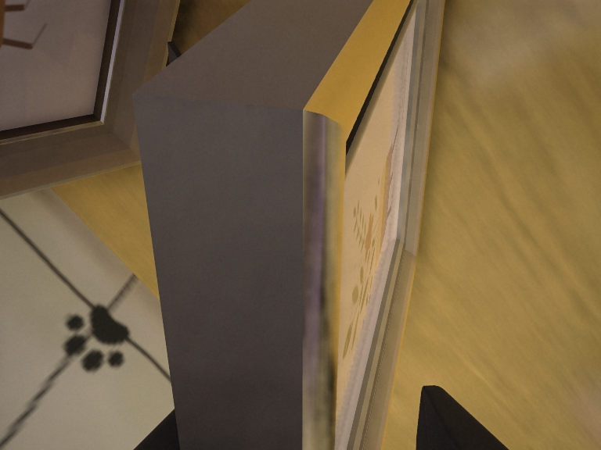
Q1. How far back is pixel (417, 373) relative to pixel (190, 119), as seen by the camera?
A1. 26.2 cm.

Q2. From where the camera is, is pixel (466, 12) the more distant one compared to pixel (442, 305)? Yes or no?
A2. No.

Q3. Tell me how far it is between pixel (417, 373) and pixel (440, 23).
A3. 16.4 cm.

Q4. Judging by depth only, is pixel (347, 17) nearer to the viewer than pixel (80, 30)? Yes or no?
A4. Yes.

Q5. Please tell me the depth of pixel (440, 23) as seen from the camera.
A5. 23.2 cm.

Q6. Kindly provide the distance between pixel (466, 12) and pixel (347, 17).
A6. 16.9 cm.

